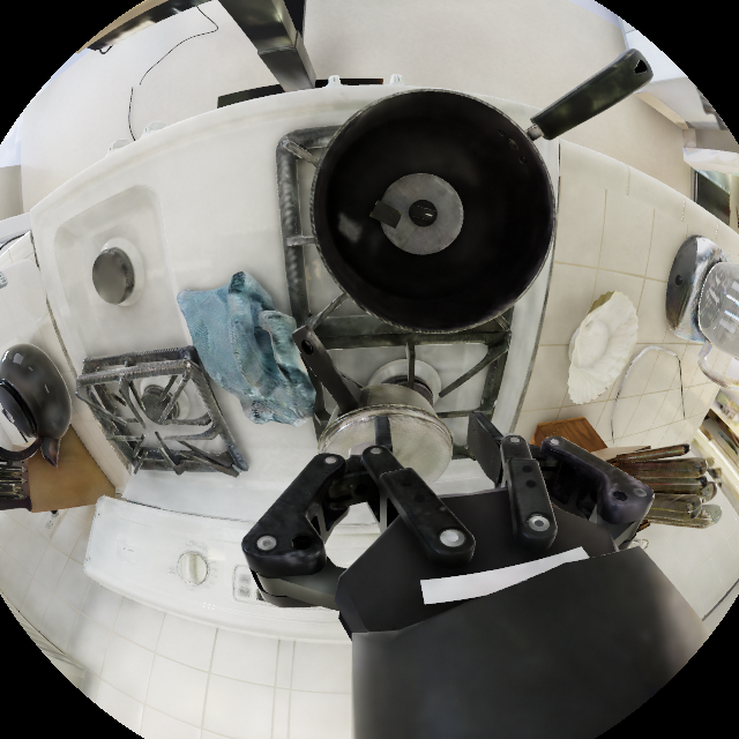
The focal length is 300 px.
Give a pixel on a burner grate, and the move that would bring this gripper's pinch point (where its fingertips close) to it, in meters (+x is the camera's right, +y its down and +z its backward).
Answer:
[320,136], offset (-0.081, -0.257, -0.057)

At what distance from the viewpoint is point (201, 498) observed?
454 millimetres

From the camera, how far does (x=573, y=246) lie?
0.925 feet

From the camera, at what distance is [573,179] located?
239 millimetres

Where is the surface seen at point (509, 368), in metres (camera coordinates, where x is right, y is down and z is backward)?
(0.194, -0.001, -0.382)

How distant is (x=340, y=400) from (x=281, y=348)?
8.0cm

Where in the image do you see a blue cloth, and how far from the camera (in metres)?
(249,364), 0.298 metres

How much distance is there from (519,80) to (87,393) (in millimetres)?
1713

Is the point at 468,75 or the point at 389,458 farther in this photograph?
the point at 468,75

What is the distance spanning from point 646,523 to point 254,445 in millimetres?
597

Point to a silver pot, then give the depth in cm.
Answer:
(389, 397), 31.7 cm

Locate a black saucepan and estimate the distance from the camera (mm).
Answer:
(420, 126), 201 mm

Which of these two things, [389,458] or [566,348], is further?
[566,348]

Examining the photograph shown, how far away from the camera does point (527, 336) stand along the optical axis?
1.149 ft

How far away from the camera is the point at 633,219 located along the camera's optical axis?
25.4 cm

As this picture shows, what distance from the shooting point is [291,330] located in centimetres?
29.3

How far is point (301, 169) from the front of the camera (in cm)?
25.9

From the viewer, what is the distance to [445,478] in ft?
1.592

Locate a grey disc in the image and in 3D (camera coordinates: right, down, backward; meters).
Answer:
(418, 185), at (0.045, -0.167, -0.233)

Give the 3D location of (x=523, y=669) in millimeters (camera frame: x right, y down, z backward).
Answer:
(19, 37, -20)

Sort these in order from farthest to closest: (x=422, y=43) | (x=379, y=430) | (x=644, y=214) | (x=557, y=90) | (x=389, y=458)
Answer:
1. (x=557, y=90)
2. (x=422, y=43)
3. (x=644, y=214)
4. (x=379, y=430)
5. (x=389, y=458)

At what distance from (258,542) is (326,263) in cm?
17.5
